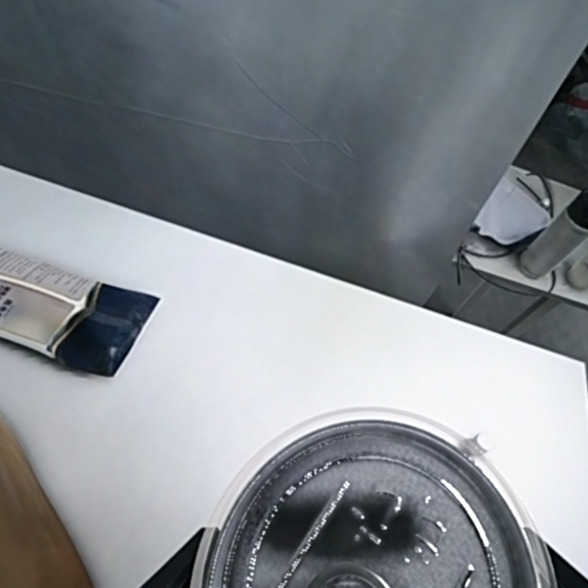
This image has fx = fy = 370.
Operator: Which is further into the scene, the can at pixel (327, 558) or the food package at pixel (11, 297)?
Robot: the food package
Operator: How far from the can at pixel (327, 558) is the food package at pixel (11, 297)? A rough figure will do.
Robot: approximately 45 cm
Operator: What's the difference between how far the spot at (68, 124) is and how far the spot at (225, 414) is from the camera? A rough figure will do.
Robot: approximately 54 cm
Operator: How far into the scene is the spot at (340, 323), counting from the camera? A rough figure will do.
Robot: approximately 46 cm
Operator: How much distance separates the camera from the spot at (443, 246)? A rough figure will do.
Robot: approximately 69 cm
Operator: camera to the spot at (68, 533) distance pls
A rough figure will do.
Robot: approximately 32 cm
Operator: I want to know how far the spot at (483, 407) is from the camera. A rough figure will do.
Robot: approximately 41 cm
